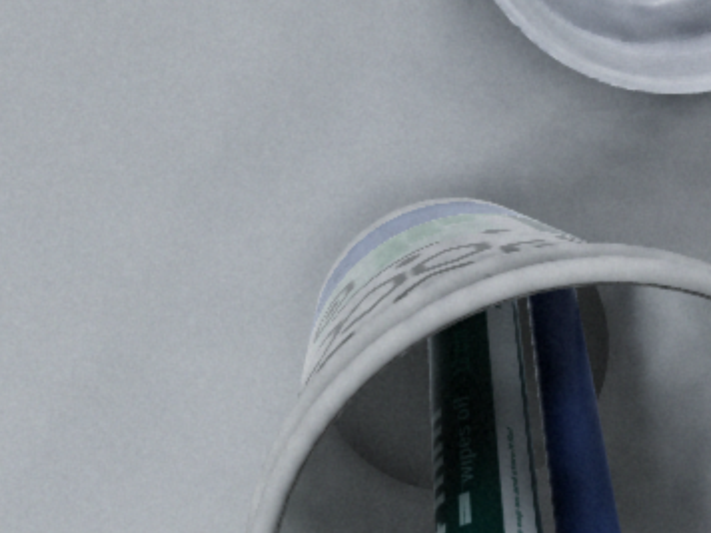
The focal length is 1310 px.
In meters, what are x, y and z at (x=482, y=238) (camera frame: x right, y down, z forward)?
(0.020, -0.004, 0.208)

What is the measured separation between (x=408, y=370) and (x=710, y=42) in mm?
91

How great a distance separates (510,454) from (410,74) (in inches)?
3.75

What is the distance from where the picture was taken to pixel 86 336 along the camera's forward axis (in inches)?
11.06

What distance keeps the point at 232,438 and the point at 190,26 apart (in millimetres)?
89

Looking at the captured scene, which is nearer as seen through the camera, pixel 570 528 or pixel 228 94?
pixel 570 528

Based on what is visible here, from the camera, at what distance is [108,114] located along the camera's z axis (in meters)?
0.270

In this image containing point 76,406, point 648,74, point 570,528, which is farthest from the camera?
point 76,406

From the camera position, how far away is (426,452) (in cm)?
27.3

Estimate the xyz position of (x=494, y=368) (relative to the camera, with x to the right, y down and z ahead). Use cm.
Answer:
(2.4, 1.7, 22.5)

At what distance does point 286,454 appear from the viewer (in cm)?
16.0

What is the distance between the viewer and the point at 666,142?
0.923ft

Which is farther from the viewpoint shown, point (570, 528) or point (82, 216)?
point (82, 216)

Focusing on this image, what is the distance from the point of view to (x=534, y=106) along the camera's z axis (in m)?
0.277

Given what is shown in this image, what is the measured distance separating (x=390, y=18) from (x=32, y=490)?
128mm

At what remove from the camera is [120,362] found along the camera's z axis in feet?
0.928

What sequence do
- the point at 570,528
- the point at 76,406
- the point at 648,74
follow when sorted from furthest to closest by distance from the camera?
the point at 76,406 > the point at 648,74 > the point at 570,528

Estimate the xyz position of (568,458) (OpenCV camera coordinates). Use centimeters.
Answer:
(3.5, 3.2, 21.8)

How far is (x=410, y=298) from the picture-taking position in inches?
6.56

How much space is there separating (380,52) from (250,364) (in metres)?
0.073

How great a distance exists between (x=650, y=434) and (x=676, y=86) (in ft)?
0.226

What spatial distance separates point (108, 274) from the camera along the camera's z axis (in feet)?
0.913

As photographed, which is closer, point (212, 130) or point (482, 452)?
point (482, 452)
